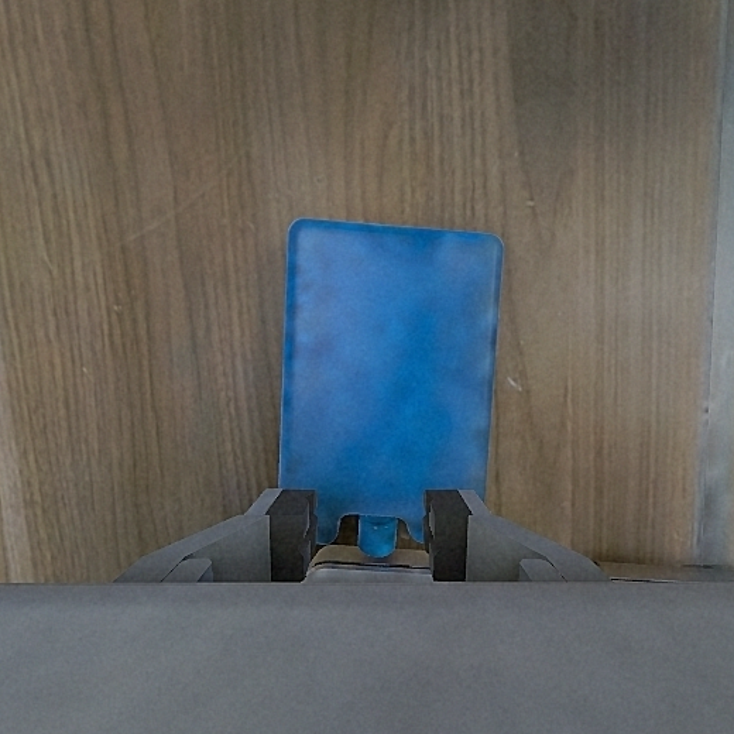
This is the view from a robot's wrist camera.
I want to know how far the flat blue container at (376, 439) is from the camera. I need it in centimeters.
~11.6 cm.
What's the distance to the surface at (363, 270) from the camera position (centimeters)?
~11.6 cm.
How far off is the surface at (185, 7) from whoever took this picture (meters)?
~0.141 m.
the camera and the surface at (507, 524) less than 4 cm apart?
No.
